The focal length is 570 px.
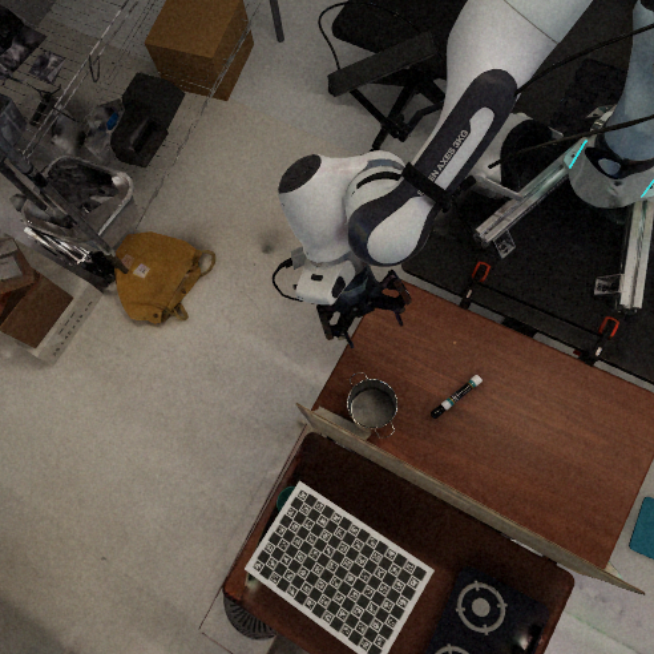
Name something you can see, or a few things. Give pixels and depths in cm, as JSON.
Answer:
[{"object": "calibration board", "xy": [321, 540], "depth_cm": 108.3}, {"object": "yellow rucksack", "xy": [150, 261], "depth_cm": 210.8}, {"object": "silver metal pot", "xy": [372, 410], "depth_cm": 114.6}, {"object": "backboard", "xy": [330, 424], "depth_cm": 99.8}]

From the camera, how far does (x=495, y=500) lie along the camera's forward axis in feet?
3.537

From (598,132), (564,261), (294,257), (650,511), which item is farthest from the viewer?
(650,511)

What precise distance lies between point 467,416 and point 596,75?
844 mm

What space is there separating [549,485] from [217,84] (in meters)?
1.965

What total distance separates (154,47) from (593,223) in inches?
70.70

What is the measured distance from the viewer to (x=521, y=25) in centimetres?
62.8

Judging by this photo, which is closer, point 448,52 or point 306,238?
point 448,52

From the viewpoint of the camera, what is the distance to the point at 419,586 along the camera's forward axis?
1041 mm

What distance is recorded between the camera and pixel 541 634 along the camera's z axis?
3.511ft

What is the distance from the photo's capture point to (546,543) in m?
0.909

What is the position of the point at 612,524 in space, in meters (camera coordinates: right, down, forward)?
(0.511, 0.358, 1.051)

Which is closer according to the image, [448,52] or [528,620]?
[448,52]

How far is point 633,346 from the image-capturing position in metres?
1.170

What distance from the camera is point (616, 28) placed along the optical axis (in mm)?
1415

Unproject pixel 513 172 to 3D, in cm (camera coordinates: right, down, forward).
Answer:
(35.6, -29.5, 114.3)

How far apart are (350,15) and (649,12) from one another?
1.170 meters

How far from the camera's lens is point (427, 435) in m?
1.125
